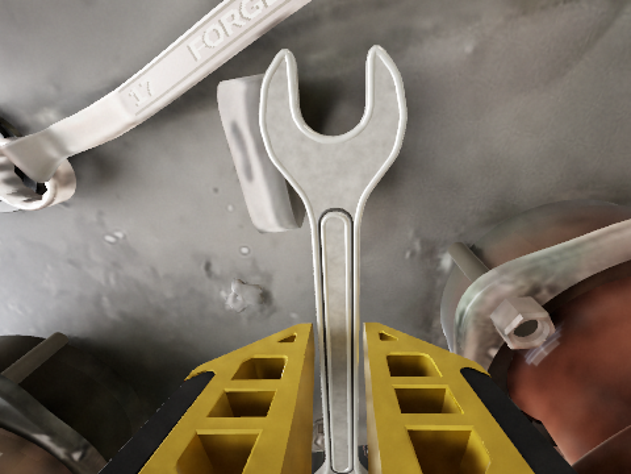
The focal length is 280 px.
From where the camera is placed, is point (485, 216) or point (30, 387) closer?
point (485, 216)

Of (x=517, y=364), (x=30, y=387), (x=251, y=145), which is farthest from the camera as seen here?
(x=30, y=387)

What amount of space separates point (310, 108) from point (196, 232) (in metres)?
0.078

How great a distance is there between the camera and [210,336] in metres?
0.166

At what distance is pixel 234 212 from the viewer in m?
0.134

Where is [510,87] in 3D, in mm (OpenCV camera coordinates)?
(78, -59, 106)

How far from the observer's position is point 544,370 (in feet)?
0.329

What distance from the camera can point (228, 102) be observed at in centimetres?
8.4

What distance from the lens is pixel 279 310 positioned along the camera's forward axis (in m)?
0.156

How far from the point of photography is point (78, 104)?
12.0cm

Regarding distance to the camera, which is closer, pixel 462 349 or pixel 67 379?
pixel 462 349

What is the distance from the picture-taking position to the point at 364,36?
0.338 feet

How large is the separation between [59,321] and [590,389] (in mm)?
243

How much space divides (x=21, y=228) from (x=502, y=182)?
0.739ft

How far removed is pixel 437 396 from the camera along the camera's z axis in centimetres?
5.7

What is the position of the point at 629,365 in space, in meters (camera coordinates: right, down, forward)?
(0.095, 0.039, 0.079)

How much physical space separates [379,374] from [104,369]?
0.610ft
